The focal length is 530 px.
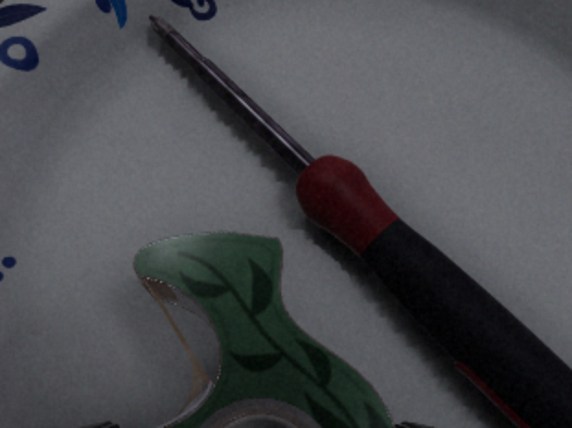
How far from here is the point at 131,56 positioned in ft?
0.56

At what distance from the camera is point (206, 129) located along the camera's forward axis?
162mm

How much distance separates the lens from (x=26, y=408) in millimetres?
131

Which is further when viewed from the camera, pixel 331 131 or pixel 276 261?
pixel 331 131

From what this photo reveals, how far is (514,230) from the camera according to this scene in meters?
0.15

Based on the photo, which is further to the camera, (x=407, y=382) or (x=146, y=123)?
(x=146, y=123)

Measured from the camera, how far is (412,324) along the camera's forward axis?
0.14m

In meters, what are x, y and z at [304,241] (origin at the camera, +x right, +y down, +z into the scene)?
(0.005, 0.008, 0.149)

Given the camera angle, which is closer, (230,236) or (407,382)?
(230,236)

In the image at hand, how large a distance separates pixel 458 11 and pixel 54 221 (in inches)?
5.74

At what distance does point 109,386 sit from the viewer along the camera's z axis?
0.13m

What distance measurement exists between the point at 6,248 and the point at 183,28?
90 mm

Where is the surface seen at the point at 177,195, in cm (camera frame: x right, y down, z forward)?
(-3.2, -0.5, 15.3)

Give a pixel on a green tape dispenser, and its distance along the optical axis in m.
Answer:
(258,318), 0.102 m

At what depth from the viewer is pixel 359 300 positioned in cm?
14.4

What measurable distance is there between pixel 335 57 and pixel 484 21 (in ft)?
0.17

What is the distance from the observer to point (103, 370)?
5.32 inches

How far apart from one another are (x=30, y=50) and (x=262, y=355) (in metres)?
0.12
